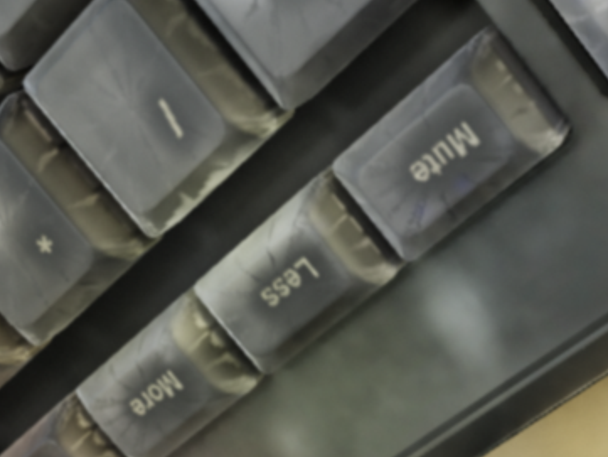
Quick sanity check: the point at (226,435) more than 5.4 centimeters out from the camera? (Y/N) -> Y.
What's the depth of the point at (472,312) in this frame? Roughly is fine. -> 10 centimeters.
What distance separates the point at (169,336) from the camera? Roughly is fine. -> 10 centimeters.
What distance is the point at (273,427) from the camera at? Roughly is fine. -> 11 centimeters.
